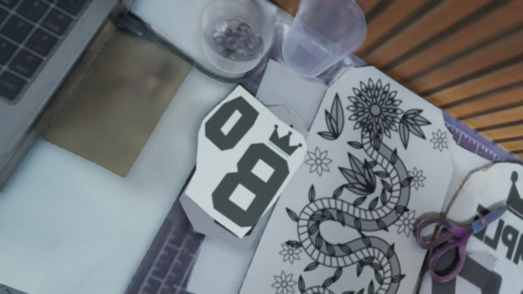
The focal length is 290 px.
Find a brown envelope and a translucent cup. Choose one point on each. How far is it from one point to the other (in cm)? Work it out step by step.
Brown envelope: pixel (91, 132), depth ≈ 22.6 cm
Translucent cup: pixel (305, 39), depth ≈ 22.4 cm
Difference across the image ≈ 18.0 cm
Depth difference = 22.6 - 22.4 = 0.2 cm
Straight-line distance = √(difference across the image² + depth difference²) = √(18.0² + 0.2²) = 18.0 cm
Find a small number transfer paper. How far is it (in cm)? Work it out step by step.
Position in the image: (233, 188)
Edge pixels: (201, 207), (275, 116)
Apparent span = √((275 - 201)² + (207 - 116)²) = 117 px
Real span ≈ 10.0 cm
Distance = focal length × real span / apparent span = 290 × 10.0 / 117 = 24.8 cm
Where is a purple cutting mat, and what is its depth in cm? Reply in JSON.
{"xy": [176, 249], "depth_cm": 23.1}
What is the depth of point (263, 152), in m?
0.253
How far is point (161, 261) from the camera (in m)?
0.227
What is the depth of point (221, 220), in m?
0.237
